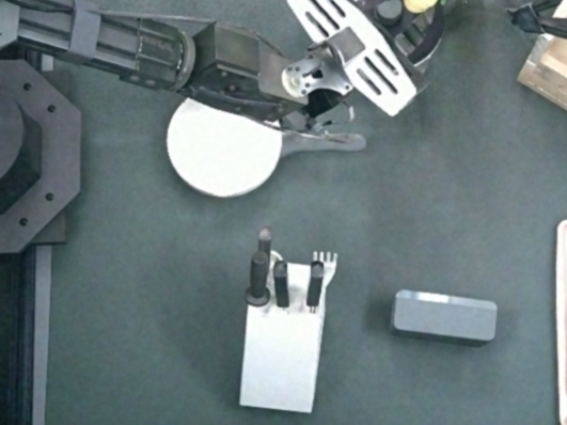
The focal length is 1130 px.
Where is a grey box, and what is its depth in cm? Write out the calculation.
Location: (422, 321)
Edge pixels: (392, 312), (496, 325)
Span in the image = √((496 − 392)² + (325 − 312)²) = 105 px
True span ≈ 10.2 cm
Distance = focal length × true span ÷ span in the image = 1130 × 10.2 ÷ 105 = 109.8 cm
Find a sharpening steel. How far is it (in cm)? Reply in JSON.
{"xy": [252, 293], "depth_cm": 101.2}
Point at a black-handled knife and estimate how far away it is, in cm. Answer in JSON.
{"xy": [314, 283], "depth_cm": 98.7}
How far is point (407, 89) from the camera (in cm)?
100.4
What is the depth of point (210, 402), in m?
1.118
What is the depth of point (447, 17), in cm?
124.4
